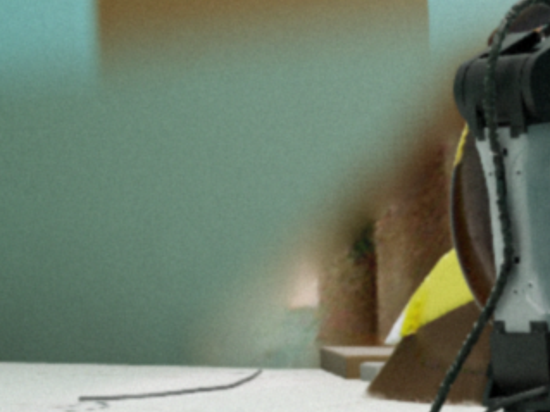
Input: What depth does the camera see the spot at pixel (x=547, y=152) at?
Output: around 1.81 m
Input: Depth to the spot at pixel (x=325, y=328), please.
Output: around 3.41 m
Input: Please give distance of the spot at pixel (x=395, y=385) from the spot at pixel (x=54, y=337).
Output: around 1.20 m
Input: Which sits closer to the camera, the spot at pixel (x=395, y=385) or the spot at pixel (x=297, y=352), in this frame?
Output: the spot at pixel (x=395, y=385)
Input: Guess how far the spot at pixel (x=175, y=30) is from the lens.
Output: around 3.62 m
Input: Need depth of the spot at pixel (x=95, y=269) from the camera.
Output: around 3.77 m
